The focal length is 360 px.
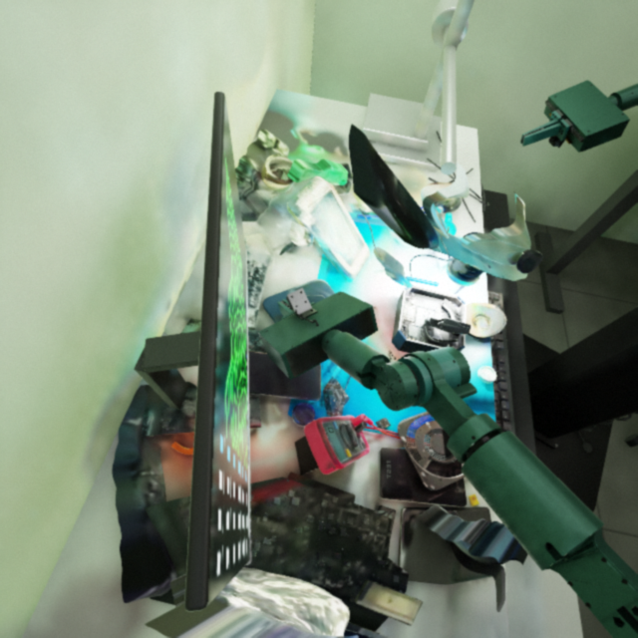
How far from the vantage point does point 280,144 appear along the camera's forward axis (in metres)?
0.90

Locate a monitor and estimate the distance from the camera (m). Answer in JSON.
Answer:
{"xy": [226, 501], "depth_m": 0.257}

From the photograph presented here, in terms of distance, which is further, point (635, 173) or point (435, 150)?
point (635, 173)

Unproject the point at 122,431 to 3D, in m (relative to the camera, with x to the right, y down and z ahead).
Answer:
(-0.307, 0.175, 0.558)

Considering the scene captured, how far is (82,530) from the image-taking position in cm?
49.5

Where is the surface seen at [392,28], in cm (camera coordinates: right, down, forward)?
(28.3, -112.3, 138.6)

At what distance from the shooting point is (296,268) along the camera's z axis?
749 millimetres

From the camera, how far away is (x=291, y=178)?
82.2cm

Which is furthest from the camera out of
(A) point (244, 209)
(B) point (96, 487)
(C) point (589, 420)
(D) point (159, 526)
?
(C) point (589, 420)

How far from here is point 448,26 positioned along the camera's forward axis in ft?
2.63

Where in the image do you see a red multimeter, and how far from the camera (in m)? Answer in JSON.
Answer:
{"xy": [347, 444], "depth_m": 0.511}

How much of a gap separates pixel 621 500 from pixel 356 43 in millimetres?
2037

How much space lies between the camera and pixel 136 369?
1.407 ft

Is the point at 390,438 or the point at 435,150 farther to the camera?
the point at 435,150

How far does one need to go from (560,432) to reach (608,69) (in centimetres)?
139.7

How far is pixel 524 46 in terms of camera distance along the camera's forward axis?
1.36m

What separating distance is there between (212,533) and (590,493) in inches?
45.27

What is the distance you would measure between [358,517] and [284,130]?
937 mm

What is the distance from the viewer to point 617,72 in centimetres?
137.2
